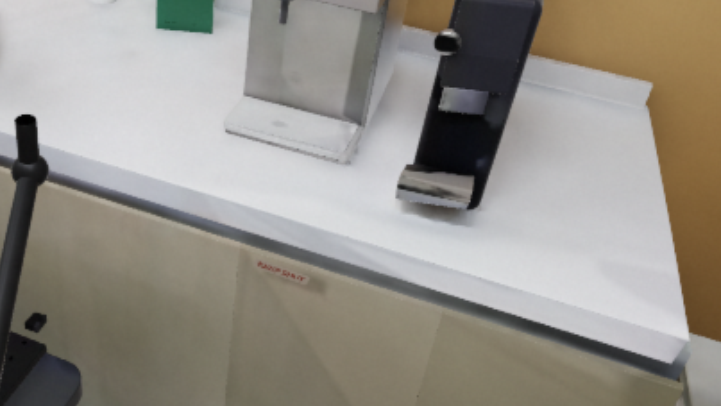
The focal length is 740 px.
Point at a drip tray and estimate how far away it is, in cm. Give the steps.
Position in the image: (281, 115)
Edges: (232, 108), (351, 139)
Size in pixels = √((351 - 232)² + (139 - 108)²) = 123 px
Physical size ≈ 20.1 cm
Depth = focal length × physical size / size in pixels = 740 × 20.1 / 123 = 120.9 cm
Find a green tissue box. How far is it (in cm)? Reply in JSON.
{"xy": [192, 9], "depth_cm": 146.9}
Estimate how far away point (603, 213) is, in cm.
111.1
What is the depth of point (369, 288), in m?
1.058
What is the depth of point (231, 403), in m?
1.280
